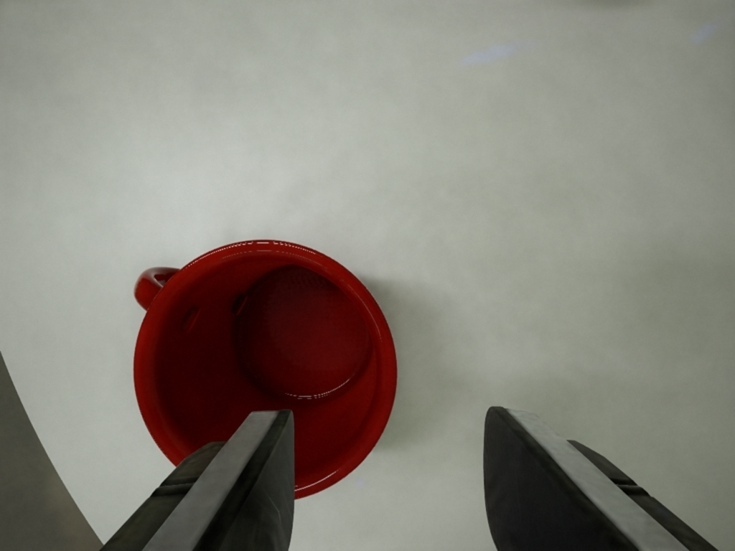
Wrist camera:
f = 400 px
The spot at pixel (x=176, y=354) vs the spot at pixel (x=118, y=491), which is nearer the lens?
the spot at pixel (x=176, y=354)
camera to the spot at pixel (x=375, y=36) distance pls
21.5cm
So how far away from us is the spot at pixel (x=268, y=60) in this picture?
21.7cm
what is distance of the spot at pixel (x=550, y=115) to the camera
21.4cm
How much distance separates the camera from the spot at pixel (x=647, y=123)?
21.3cm
